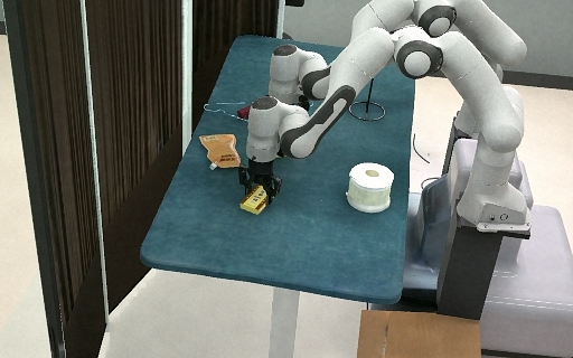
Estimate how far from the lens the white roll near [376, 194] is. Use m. 2.53 metres.
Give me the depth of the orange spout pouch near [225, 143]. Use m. 2.77 metres.
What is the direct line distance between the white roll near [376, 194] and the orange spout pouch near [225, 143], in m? 0.55 metres.
